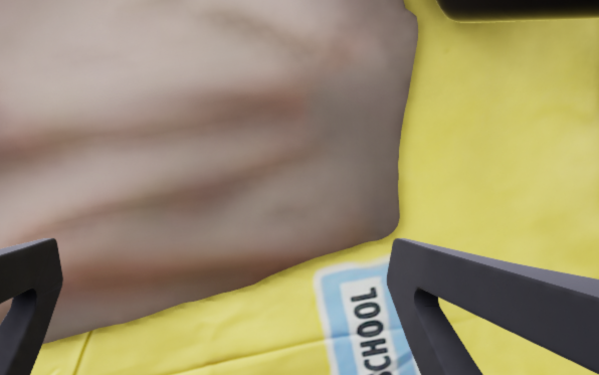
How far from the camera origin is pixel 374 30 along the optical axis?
0.778ft

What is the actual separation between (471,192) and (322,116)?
107 mm

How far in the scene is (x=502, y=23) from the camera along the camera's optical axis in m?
0.254

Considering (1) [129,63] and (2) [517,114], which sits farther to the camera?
(2) [517,114]

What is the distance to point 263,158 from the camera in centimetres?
23.7

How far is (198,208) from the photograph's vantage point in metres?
0.238

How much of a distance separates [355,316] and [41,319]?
22.3cm

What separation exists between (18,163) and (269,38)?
0.170 metres

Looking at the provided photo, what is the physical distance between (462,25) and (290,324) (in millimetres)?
213

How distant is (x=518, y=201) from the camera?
27.8 centimetres

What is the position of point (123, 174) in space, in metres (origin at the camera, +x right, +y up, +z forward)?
(-0.108, 0.008, 0.222)

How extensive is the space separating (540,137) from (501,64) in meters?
0.051

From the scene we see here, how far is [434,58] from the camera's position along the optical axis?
25.3 cm

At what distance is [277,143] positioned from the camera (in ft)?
0.781

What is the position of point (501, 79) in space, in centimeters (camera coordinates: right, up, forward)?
(11.4, 6.4, 26.1)

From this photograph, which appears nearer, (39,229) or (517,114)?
(39,229)

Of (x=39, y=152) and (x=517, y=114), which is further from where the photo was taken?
(x=517, y=114)

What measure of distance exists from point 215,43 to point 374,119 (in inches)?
4.10

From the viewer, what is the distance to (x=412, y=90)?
0.255 m

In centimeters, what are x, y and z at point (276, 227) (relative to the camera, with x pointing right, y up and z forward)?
(-1.7, -2.5, 24.8)

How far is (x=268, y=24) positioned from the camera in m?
0.221
